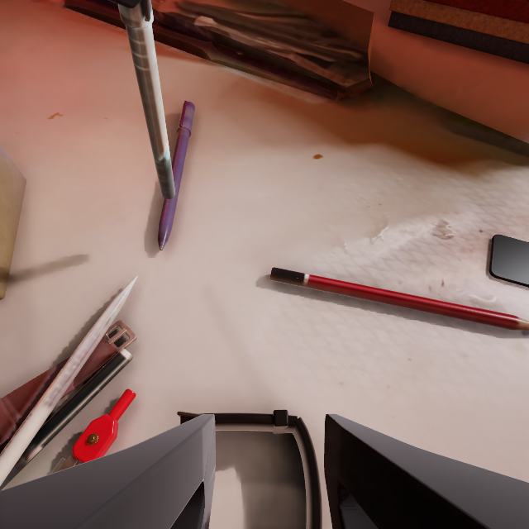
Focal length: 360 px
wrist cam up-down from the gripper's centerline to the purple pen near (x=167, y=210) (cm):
up 5.8
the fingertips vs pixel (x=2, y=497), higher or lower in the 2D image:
higher
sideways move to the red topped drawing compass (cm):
left 8.5
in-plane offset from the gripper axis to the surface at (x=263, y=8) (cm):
left 0.3, then up 27.5
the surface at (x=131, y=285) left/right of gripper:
left
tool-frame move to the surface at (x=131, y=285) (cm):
left 8.3, then up 1.1, then forward 14.2
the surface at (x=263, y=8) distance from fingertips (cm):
43.4
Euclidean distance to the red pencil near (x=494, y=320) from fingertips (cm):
18.7
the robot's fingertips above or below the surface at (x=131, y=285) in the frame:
below
